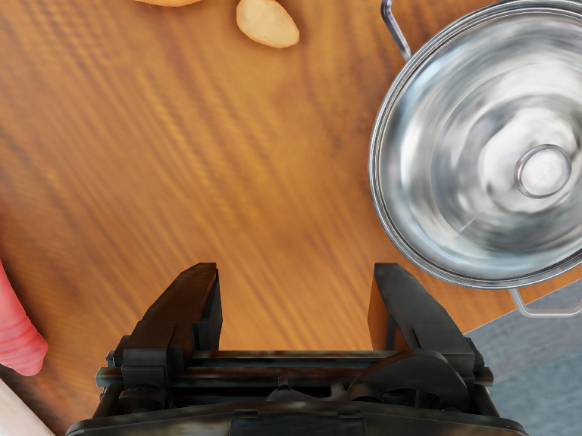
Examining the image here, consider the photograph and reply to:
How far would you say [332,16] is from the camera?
0.170 metres

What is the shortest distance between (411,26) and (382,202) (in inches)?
2.63

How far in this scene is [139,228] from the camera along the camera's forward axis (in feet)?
0.646

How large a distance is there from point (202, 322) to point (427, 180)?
0.084 m

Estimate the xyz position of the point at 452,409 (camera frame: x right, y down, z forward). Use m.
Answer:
(0.038, 0.045, 0.110)

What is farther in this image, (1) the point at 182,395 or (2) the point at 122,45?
(2) the point at 122,45

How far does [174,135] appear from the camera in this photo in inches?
7.24

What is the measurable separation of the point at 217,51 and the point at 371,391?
0.427 ft

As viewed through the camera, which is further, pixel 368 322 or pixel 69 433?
pixel 368 322

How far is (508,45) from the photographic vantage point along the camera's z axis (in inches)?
5.57

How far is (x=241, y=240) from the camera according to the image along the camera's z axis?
7.86 inches

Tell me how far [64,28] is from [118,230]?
0.262ft

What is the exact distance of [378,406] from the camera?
10.1 cm

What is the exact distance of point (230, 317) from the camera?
0.697 ft

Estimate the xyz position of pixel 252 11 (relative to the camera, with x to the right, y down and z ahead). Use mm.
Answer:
(-13, -71, 160)

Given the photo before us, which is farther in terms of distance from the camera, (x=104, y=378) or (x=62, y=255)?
(x=62, y=255)

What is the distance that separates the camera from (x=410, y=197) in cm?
15.8

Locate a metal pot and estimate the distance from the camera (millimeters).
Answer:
(388, 17), 146 millimeters
